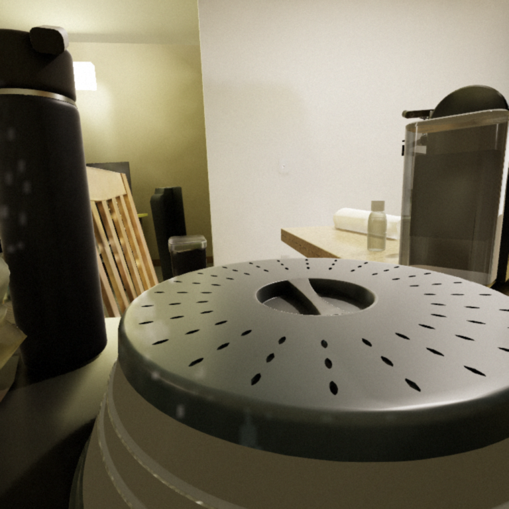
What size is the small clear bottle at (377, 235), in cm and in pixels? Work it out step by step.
True size: about 7.5 cm
Edges: (377, 211), (377, 251)
Size in pixels = 251 - 211 = 40 px
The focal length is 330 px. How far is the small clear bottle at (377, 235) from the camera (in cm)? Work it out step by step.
Depth = focal length * true size / size in pixels = 330 * 7.5 / 40 = 61.9 cm
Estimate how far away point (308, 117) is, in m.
2.325
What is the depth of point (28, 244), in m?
0.248
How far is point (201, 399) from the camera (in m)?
0.100
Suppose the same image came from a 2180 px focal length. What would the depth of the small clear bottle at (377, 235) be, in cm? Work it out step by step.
Depth = focal length * true size / size in pixels = 2180 * 7.5 / 40 = 408.8 cm
